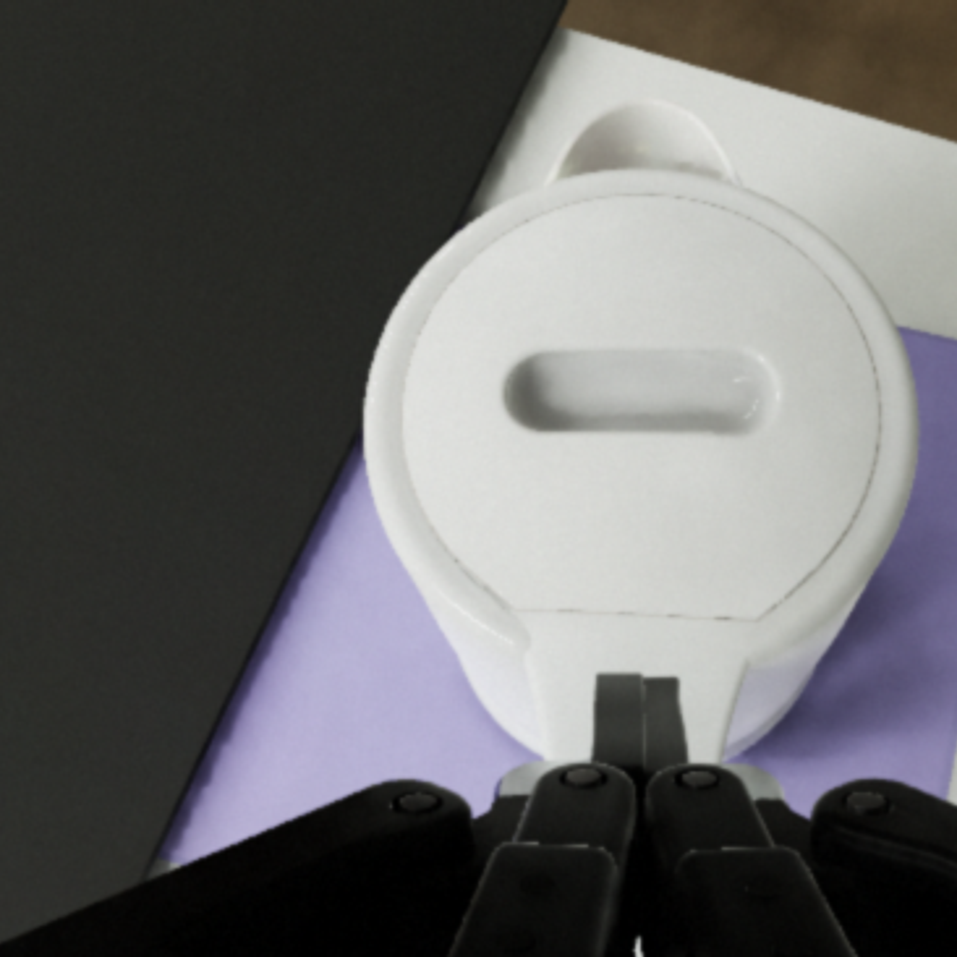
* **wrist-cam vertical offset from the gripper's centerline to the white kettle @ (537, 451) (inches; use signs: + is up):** 1.2
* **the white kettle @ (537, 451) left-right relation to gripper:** left
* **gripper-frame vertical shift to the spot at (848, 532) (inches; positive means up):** 0.6
